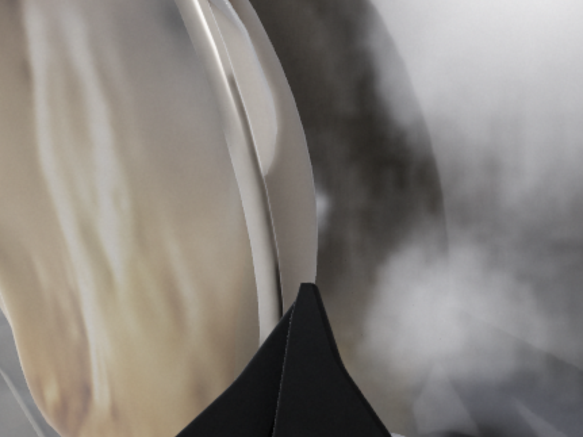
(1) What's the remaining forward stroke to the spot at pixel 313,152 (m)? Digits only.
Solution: 0.051
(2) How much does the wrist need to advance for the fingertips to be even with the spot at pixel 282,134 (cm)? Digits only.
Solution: 2.6
